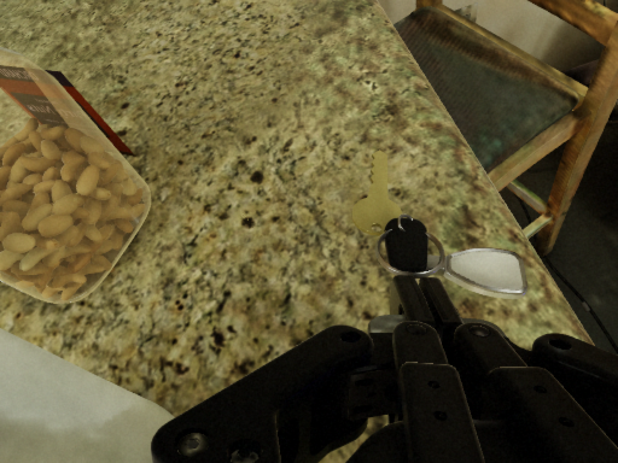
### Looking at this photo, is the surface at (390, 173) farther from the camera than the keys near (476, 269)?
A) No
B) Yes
B

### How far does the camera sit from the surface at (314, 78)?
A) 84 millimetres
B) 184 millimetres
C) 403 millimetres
C

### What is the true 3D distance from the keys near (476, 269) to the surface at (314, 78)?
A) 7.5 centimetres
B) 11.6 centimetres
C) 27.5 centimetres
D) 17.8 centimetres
C

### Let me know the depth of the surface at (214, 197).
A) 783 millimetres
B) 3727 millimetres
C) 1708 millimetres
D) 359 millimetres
D

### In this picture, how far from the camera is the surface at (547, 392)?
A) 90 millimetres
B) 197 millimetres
A

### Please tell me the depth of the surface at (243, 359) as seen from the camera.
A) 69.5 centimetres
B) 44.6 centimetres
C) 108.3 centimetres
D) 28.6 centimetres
D

